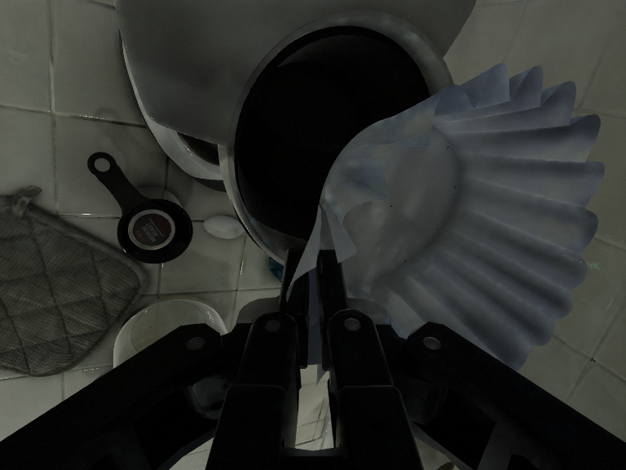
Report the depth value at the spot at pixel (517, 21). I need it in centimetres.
44.4 centimeters

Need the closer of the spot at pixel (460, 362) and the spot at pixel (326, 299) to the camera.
the spot at pixel (460, 362)

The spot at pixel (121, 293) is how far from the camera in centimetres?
47.9 centimeters

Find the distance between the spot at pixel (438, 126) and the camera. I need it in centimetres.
17.2 centimeters

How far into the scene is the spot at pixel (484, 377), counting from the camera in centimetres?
7.9 centimeters

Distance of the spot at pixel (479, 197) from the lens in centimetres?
19.2 centimeters

